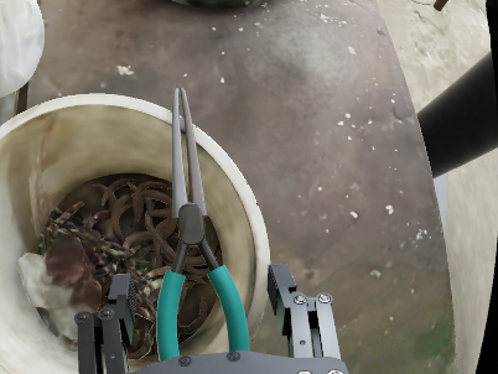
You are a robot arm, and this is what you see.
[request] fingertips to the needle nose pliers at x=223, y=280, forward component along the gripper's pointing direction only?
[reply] 15 millimetres
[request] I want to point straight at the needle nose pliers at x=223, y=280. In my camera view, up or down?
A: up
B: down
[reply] B
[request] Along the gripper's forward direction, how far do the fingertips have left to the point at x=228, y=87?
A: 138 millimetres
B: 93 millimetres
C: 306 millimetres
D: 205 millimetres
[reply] C
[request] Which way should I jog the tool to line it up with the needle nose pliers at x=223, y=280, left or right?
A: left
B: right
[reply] B
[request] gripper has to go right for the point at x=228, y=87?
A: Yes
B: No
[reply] A
